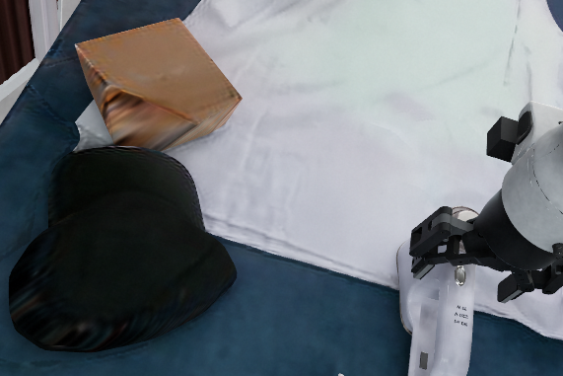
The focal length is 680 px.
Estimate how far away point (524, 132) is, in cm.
55.9
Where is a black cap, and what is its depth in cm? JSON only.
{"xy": [124, 200], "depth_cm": 68.6}
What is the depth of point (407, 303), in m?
0.741
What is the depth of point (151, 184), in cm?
71.5
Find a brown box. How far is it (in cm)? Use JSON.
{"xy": [169, 77], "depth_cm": 74.9}
